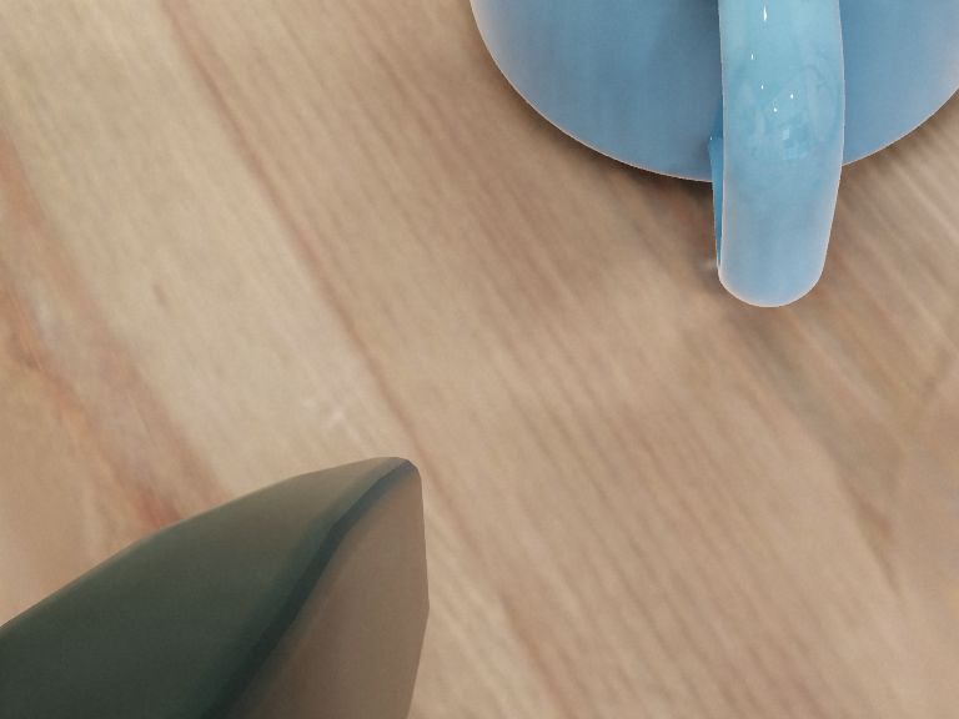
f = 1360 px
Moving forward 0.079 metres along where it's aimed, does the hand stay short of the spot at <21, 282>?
yes

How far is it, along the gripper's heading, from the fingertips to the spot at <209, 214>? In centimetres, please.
Approx. 11.2 centimetres.

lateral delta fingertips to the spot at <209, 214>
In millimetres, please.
Maybe 69 millimetres left.

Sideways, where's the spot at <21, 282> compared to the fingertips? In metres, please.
0.094 metres left to line up with the spot at <21, 282>.

